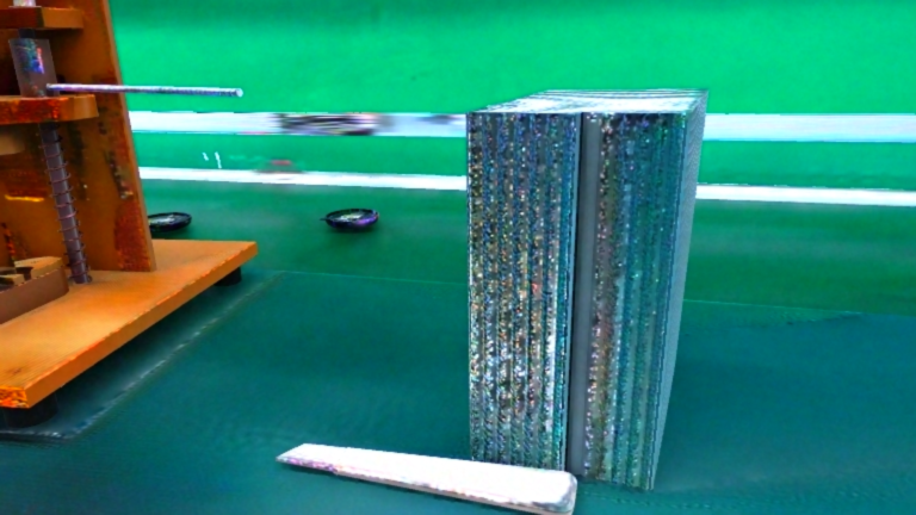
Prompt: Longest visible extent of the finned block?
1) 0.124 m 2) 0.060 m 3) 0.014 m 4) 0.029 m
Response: 1

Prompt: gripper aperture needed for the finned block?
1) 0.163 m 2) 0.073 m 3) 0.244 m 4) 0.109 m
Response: 2

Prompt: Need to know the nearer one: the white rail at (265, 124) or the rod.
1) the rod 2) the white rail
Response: 1

